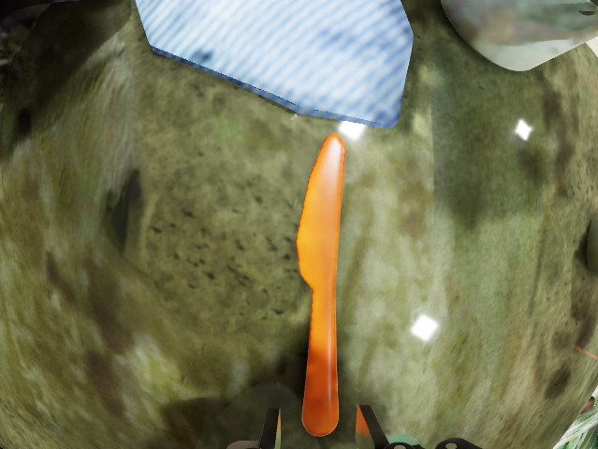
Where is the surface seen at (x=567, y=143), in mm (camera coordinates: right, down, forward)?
(196, -59, 149)

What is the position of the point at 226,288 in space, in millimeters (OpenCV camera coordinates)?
(-39, 34, 152)

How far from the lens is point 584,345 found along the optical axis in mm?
157

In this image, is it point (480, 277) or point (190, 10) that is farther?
point (480, 277)

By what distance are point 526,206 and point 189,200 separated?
0.203 m

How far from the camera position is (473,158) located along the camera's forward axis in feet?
0.490

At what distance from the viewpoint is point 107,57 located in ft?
0.476

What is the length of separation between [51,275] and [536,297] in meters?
0.332

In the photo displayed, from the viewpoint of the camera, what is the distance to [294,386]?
0.156 meters

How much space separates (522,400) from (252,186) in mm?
255

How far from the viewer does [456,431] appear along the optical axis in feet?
0.521

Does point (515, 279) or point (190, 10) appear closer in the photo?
point (190, 10)

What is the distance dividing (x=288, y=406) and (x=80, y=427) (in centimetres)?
18.4

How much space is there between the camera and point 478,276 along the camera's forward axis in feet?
0.502

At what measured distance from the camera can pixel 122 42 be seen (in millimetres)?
145

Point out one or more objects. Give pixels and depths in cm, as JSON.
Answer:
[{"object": "orange plastic knife", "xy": [324, 366], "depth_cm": 14.5}]

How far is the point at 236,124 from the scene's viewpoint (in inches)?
5.84
